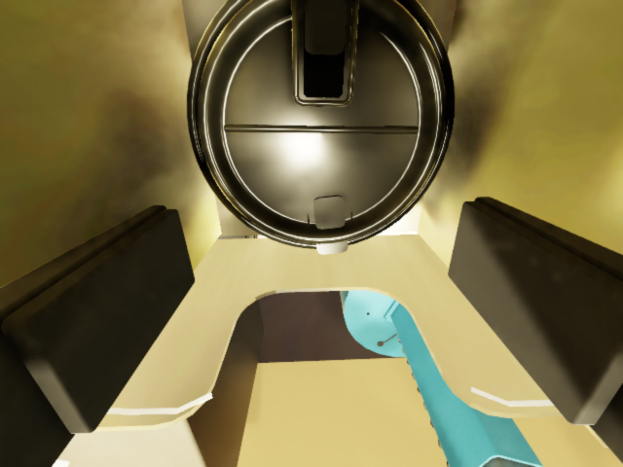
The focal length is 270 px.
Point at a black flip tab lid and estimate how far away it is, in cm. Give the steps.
Location: (358, 95)
Opposite edges: (188, 124), (452, 124)
Span in the image = 452 - 188 = 264 px
Actual span ≈ 8.5 cm
Depth = focal length × actual span / span in the image = 270 × 8.5 / 264 = 8.7 cm
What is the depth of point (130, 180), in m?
0.07
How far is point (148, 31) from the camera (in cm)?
7.6
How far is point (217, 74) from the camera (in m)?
0.08
